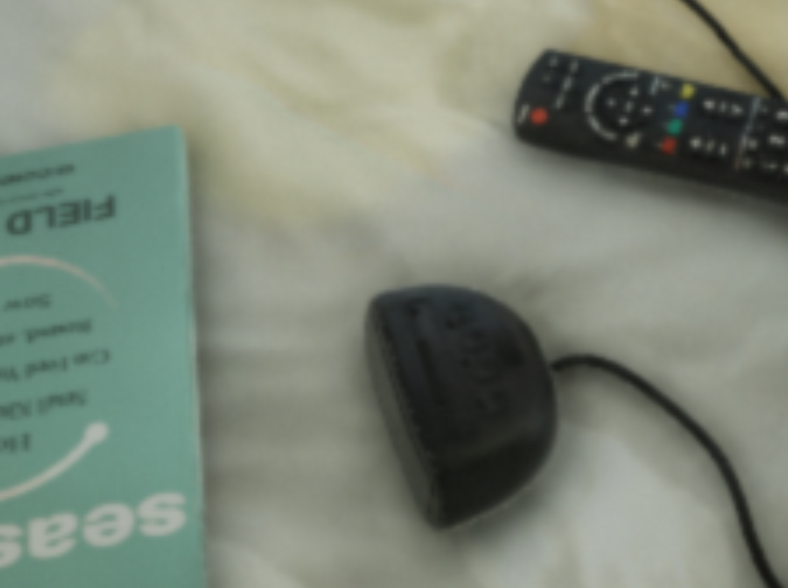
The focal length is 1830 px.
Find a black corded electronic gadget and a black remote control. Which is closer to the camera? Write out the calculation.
Black corded electronic gadget: pixel (471, 425), depth ~ 72.4 cm
Black remote control: pixel (684, 127), depth ~ 84.5 cm
Comparison: 72.4 < 84.5
Closer: black corded electronic gadget
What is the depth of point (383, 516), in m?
0.747
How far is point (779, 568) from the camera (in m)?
0.722
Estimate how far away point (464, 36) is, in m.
0.903
